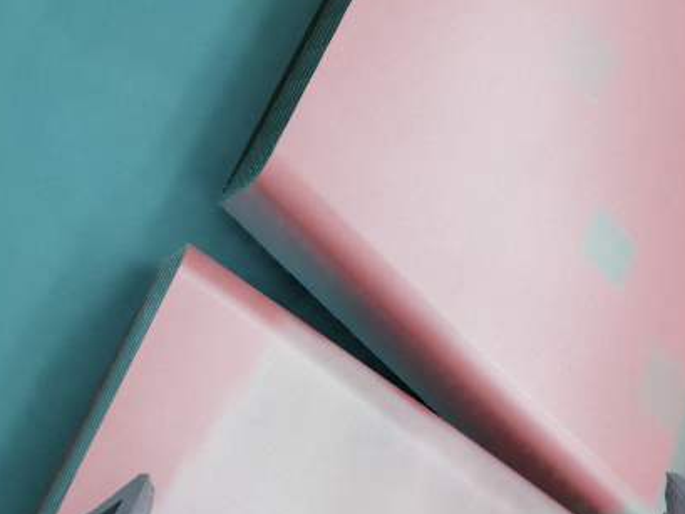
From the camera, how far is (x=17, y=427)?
0.922 ft

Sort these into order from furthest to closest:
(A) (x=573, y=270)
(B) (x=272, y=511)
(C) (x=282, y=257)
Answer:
(C) (x=282, y=257), (A) (x=573, y=270), (B) (x=272, y=511)

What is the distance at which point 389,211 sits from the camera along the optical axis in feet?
0.784

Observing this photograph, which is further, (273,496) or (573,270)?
(573,270)

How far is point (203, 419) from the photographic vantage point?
0.222m

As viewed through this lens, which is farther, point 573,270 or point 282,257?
point 282,257

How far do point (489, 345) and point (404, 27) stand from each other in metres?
0.078

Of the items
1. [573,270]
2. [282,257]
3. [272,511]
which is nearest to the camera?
[272,511]

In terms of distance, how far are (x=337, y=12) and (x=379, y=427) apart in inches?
4.35

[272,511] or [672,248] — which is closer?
[272,511]

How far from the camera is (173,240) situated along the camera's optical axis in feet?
0.976

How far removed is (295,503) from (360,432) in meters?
0.021

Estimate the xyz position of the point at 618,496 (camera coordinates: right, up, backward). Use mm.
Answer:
(66, -58, -248)

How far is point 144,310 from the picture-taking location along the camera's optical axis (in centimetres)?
27.1

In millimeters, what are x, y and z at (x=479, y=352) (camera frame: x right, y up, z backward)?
(32, -22, -241)

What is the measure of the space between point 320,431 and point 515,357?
0.050 m

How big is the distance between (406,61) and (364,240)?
0.044 meters

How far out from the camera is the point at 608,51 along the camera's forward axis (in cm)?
25.8

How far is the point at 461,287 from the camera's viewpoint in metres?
0.241

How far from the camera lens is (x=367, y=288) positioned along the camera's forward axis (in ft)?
0.796

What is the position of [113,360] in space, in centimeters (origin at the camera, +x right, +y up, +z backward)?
(-6.4, -2.9, -28.8)

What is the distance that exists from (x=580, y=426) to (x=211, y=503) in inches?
3.50

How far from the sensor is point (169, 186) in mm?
299
